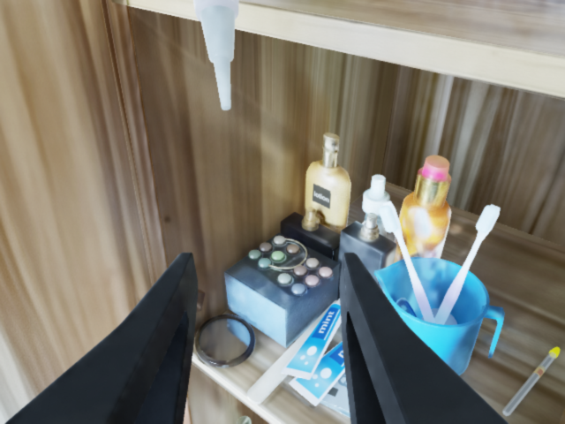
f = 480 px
Is the gripper's aim off the small white glue tube @ x=223, y=26 by no more than 0.9 inches? Yes or no? Answer: no
how far is the hand from the blue-grey box @ x=275, y=283 at the finger tips
Answer in a sentence. Answer: It's 17.2 inches.
Left or right of the gripper: the blue toothpaste tube @ x=312, y=348? Tell me briefly. Answer: Confirmed: right.
Is the fingertip distance to the round black mirror @ x=228, y=351 shorter than 9.7 inches? Yes or no? Answer: no
How far do I need to slide sideways to line up with the orange bottle @ x=422, y=227? Answer in a sentence. Answer: That's 6.1 inches right.
